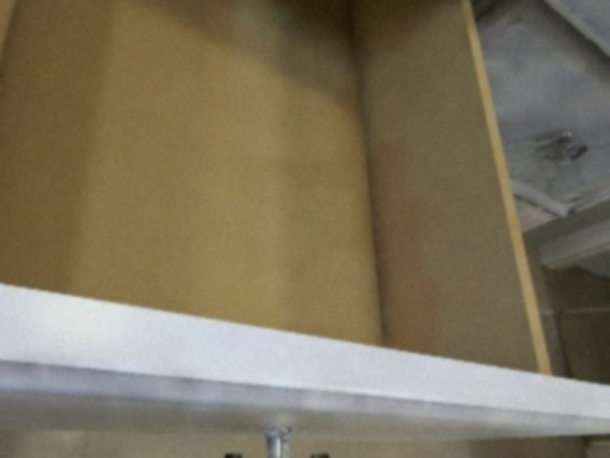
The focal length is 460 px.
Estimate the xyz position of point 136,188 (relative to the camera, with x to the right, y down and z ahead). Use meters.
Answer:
(-0.098, -0.020, 0.253)

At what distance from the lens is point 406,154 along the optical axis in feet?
1.17

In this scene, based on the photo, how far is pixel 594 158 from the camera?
0.54 meters

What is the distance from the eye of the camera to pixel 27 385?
8.3 centimetres

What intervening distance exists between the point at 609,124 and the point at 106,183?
471mm

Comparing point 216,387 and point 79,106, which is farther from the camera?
point 79,106

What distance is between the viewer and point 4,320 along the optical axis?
0.08 m

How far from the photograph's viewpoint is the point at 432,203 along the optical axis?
0.32 m

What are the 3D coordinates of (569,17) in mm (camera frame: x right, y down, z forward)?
(180, -142, 367)

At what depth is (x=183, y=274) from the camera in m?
0.25

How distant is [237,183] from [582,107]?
347 millimetres

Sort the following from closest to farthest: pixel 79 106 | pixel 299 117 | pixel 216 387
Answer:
pixel 216 387
pixel 79 106
pixel 299 117

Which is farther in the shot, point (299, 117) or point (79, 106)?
point (299, 117)

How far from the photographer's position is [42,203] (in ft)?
0.71

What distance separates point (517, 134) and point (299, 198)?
0.28 m

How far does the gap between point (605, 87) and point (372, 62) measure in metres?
0.20

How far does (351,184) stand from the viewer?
0.37 metres
